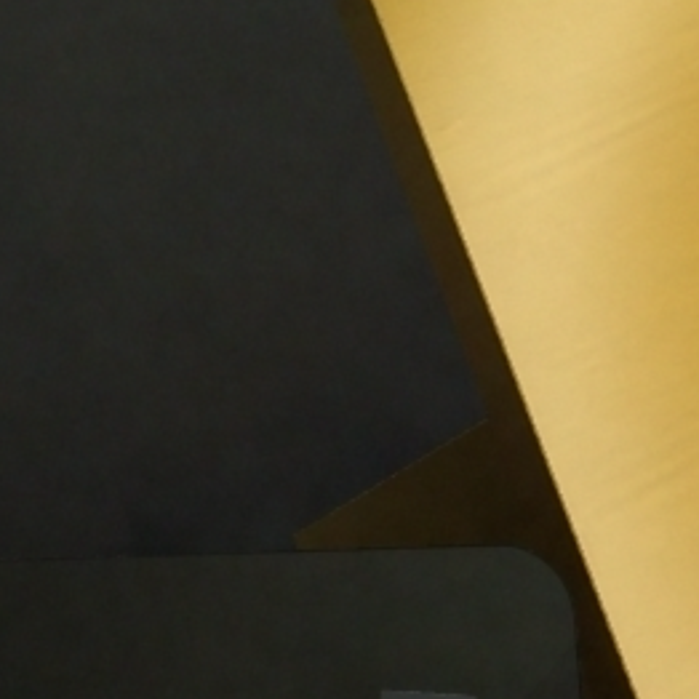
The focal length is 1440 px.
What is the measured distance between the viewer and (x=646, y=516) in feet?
1.465

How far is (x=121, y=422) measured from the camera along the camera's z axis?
4.619 feet

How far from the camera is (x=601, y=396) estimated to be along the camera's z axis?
0.452 meters

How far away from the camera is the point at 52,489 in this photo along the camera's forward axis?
138.4cm

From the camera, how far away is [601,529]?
443 mm

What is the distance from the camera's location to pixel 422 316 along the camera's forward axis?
4.859 feet

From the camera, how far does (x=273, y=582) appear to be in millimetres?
421

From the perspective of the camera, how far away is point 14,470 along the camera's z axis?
1.381 meters

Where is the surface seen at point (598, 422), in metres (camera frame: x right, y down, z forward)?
(0.076, 0.022, 0.450)

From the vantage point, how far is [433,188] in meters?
0.466
